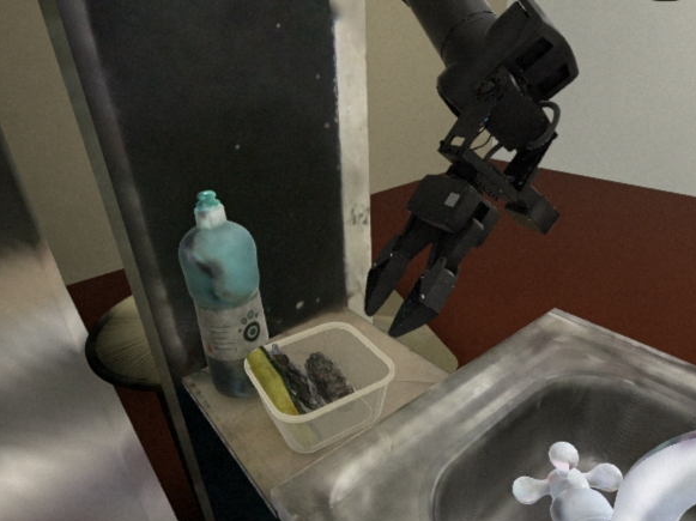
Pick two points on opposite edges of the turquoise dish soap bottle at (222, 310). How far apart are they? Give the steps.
Actual span ≈ 7.4 cm
Edges: (197, 317), (260, 301)
Apparent span = √((260 − 197)² + (317 − 301)²) = 65 px
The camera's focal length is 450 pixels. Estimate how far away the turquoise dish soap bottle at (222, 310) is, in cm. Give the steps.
Depth = focal length × actual span ÷ apparent span = 450 × 7.4 ÷ 65 = 51.2 cm
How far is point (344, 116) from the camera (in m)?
0.627
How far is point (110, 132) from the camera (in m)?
0.462
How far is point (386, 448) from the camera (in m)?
0.483
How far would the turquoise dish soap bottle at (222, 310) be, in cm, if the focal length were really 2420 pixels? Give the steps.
Depth = focal length × actual span ÷ apparent span = 2420 × 7.4 ÷ 65 = 275.5 cm
